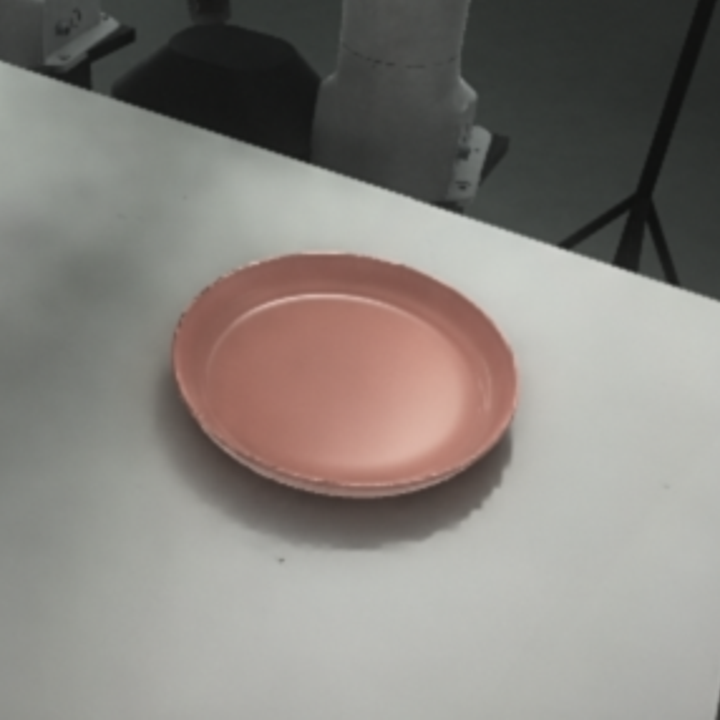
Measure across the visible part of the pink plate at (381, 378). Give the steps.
Real size ≈ 19.9 cm
Edges: (174, 373), (517, 373)
Size in the image = 517 - 174 = 343 px
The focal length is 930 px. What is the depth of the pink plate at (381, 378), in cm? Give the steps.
Depth = focal length × real size / size in the image = 930 × 19.9 / 343 = 54.0 cm
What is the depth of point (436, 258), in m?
0.67
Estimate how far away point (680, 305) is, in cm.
63.5
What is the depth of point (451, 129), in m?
0.84
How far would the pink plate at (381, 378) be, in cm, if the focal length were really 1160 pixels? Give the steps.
Depth = focal length × real size / size in the image = 1160 × 19.9 / 343 = 67.3 cm
